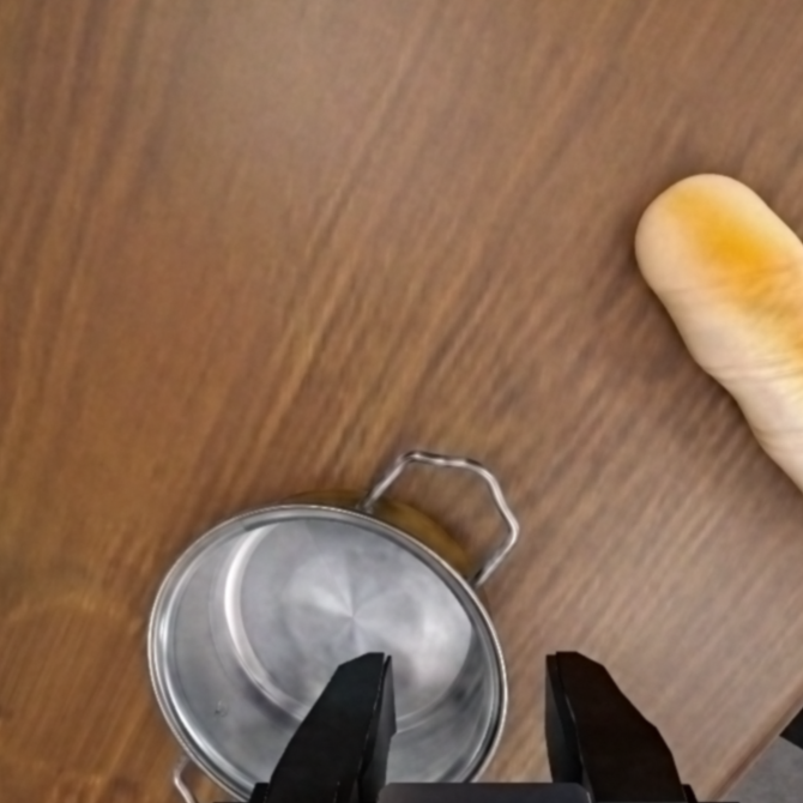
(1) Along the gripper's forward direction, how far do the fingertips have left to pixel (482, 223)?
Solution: 0.036 metres
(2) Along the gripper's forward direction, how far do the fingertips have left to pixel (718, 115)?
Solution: 0.029 metres
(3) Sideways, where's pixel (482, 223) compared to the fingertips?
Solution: right 0.004 metres
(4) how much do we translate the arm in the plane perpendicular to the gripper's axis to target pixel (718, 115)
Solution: right 0.062 metres, up 0.141 metres
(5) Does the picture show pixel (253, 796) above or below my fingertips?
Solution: below
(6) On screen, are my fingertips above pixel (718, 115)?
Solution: no
